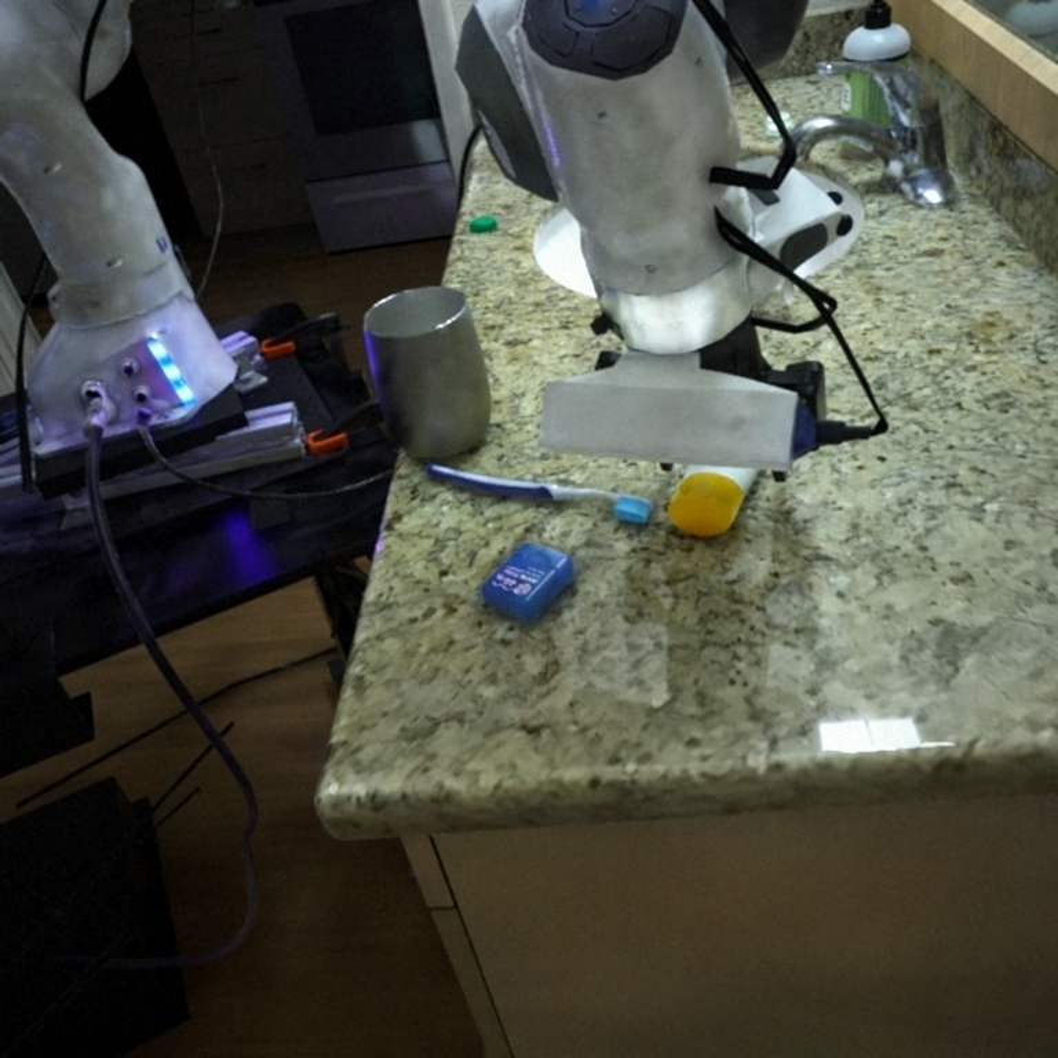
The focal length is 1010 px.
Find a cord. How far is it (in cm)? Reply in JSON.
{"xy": [245, 495], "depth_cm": 91.6}
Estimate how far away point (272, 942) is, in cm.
141.4
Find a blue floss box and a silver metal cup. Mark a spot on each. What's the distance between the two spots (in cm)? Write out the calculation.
Blue floss box: pixel (540, 575), depth ≈ 62.5 cm
Silver metal cup: pixel (420, 416), depth ≈ 74.7 cm
Difference across the image ≈ 14.2 cm
Depth difference = 74.7 − 62.5 = 12.2 cm
Distance = √(difference across the image² + depth difference²) = √(14.2² + 12.2²) = 18.7 cm
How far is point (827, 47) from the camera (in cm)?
137.7
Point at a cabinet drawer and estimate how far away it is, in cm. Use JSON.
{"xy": [433, 887], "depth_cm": 63.6}
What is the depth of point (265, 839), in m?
1.56
